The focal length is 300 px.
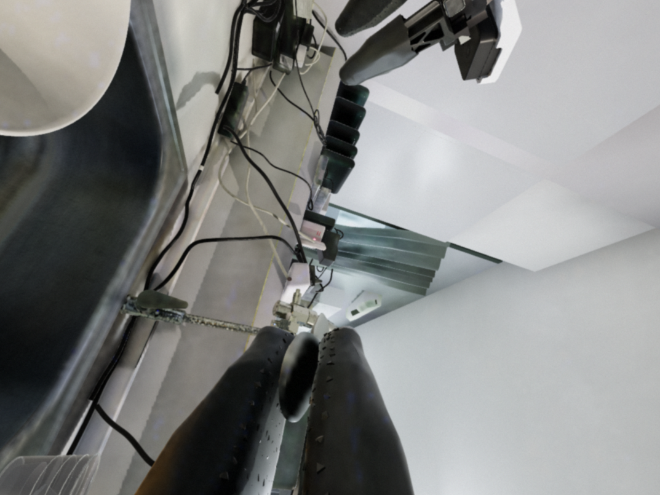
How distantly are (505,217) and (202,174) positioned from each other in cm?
155.9

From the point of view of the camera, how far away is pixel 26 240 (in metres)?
0.465

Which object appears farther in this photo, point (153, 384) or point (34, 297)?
point (153, 384)

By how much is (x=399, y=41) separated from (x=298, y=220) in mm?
548

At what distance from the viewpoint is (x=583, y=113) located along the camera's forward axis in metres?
1.028

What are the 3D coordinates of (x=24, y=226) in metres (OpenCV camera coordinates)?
(-0.443, -0.029, 0.470)

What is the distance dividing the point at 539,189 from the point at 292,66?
125.3 centimetres

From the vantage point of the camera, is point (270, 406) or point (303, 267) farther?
point (303, 267)

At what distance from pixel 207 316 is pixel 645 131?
1543 mm

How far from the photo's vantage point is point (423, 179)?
4.866 feet

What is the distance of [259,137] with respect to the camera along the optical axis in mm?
840

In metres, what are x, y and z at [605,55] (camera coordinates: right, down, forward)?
(0.816, -0.565, 0.867)

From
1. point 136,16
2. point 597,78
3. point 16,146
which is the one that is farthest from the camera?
point 597,78

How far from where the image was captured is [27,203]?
1.581ft

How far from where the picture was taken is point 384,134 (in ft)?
4.239

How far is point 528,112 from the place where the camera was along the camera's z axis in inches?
42.06

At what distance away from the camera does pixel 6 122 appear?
16.1 centimetres
